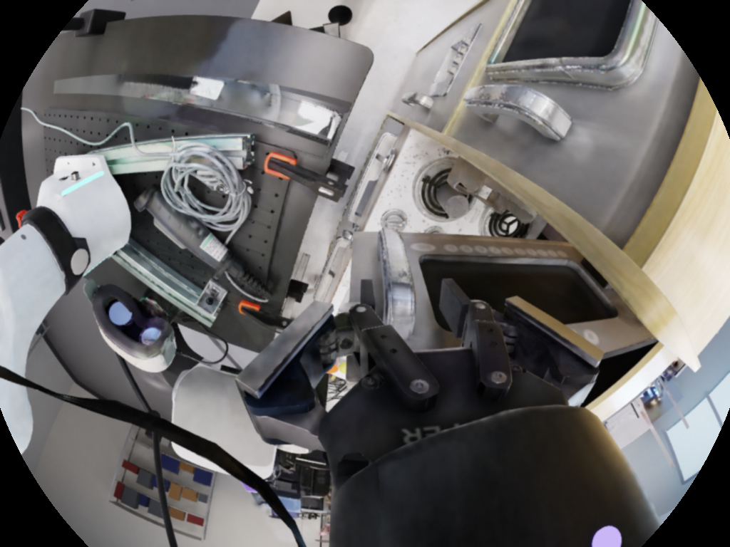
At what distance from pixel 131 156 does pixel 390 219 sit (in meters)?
0.457

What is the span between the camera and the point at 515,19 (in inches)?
5.58

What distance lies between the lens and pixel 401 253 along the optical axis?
0.593ft

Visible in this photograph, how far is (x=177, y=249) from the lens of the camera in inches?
14.77

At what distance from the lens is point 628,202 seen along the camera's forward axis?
0.219ft

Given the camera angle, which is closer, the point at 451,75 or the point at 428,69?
the point at 451,75

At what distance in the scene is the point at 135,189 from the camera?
11.98 inches

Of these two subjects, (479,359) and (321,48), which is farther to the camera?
(321,48)

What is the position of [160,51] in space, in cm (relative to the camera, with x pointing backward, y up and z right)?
(-19.6, 30.2, -27.8)

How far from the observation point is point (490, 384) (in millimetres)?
69

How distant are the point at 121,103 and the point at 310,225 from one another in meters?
0.923

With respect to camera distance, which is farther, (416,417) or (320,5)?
(320,5)

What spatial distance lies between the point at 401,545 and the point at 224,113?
1.273 feet

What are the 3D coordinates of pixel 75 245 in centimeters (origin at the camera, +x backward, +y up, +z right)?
(-18.8, 3.4, -35.3)

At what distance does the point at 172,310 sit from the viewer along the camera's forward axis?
421 millimetres

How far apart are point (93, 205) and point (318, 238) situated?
38.50 inches

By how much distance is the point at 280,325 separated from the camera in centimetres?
43.5
